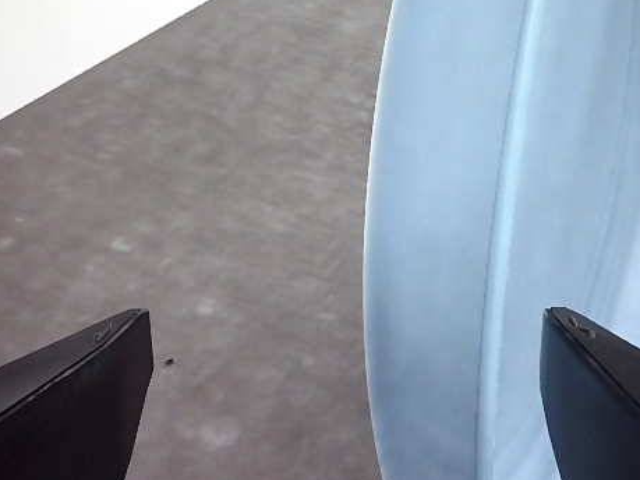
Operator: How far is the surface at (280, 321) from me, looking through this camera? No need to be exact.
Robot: About 0.47 meters from the camera.
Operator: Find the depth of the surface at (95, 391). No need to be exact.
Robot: It's 0.11 meters away.
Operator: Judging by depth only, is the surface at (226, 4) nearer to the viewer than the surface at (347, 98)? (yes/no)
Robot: No.
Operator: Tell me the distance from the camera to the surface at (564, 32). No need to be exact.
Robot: Looks like 0.18 meters.
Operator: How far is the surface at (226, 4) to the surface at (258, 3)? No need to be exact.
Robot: About 0.03 meters.
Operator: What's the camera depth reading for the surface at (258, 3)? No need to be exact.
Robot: It's roughly 0.79 meters from the lens.
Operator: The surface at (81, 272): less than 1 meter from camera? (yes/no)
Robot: Yes.
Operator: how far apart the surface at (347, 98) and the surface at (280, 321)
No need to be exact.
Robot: 0.22 meters or so.
